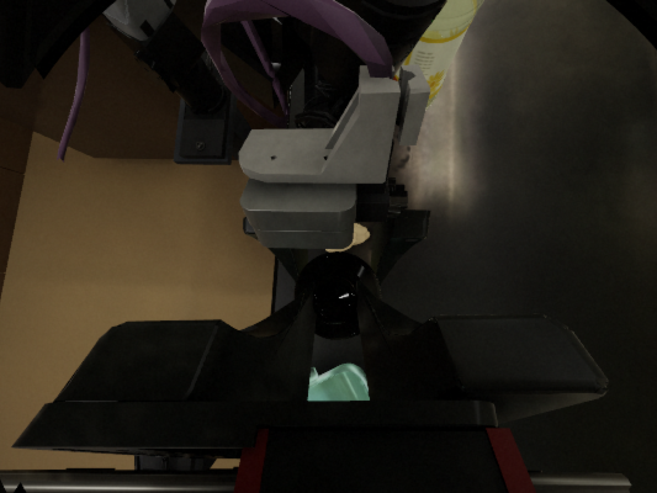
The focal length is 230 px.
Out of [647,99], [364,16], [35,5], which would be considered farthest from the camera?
[647,99]

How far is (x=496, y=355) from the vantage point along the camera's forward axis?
3.1cm

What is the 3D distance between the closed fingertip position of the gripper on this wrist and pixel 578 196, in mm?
429

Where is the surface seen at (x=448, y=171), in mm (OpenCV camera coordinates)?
(190, -118, 361)

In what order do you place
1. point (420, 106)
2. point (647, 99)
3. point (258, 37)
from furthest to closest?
point (647, 99) > point (258, 37) > point (420, 106)

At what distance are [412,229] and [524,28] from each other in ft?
1.66

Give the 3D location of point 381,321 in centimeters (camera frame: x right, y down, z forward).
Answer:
(1.9, 2.6, 8.1)

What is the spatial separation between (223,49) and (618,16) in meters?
0.62

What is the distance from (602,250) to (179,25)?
62.6 centimetres

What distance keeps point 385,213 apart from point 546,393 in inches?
2.75

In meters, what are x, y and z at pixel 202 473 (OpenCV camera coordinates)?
(-0.016, 0.029, 0.030)

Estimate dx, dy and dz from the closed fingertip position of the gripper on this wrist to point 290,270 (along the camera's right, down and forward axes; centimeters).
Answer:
(-3.6, -0.1, 5.0)

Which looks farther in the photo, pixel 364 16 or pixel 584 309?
pixel 584 309

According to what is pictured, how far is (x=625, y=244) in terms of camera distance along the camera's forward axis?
1.069 ft

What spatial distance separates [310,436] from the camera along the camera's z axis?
2.8 cm

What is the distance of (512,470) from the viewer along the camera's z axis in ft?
0.08

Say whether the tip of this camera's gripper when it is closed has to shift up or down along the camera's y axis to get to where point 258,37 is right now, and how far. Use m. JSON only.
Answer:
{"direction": "up", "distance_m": 0.147}

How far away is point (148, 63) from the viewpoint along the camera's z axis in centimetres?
27.7

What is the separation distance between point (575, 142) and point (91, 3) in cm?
53.7

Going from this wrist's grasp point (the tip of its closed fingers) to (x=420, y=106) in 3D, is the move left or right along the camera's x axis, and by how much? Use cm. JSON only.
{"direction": "right", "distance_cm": 2.0}

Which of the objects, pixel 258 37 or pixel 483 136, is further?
pixel 483 136

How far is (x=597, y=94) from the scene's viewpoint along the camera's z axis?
351 millimetres

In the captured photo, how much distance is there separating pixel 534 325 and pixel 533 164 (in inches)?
17.68

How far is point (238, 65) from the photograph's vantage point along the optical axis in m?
0.16

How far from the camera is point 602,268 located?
32.6 centimetres

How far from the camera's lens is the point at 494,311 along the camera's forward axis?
33.4 cm

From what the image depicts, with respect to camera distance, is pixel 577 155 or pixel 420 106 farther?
pixel 577 155
